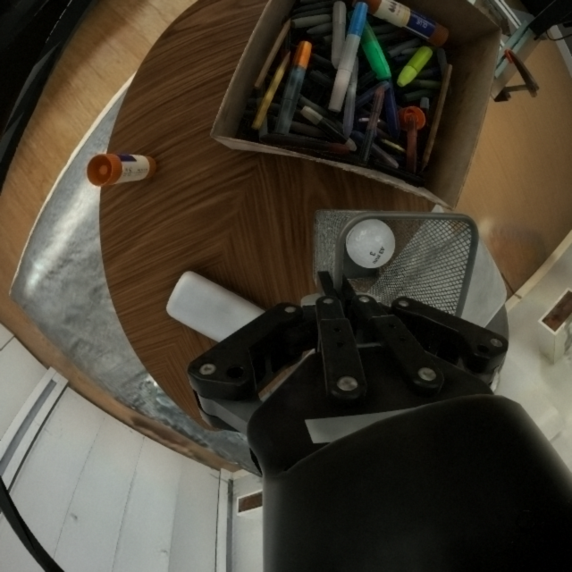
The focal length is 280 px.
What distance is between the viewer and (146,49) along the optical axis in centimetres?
83.9

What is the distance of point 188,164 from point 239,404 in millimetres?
269

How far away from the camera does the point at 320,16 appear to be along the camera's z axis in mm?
180

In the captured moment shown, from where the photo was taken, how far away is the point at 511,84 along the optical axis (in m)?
0.96

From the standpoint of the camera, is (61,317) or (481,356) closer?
(481,356)

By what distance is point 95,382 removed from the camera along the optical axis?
1.03m

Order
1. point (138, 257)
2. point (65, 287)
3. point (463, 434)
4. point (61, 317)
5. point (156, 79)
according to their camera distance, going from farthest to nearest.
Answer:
1. point (61, 317)
2. point (65, 287)
3. point (138, 257)
4. point (156, 79)
5. point (463, 434)

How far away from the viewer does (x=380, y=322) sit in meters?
0.10

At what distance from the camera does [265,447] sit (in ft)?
0.21

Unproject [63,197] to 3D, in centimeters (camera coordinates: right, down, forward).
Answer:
(-75.3, -30.0, 70.1)

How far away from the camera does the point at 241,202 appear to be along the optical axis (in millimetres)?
295

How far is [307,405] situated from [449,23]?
14.63 inches

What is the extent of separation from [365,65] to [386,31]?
0.06 meters

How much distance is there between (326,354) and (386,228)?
15.9 centimetres

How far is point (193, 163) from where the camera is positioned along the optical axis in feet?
0.89

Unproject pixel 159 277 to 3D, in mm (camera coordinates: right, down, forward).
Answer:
(-155, -10, 320)

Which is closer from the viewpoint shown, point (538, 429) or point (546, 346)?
point (538, 429)

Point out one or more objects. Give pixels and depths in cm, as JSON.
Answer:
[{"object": "reddish-brown pen", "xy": [376, 102], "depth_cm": 21.2}, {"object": "glue stick", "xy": [121, 164], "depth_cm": 18.6}, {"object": "brown pencil", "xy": [258, 78], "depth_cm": 19.5}, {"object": "grey mesh basket", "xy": [338, 256], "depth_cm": 13.7}, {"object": "marker", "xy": [343, 74], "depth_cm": 19.6}]
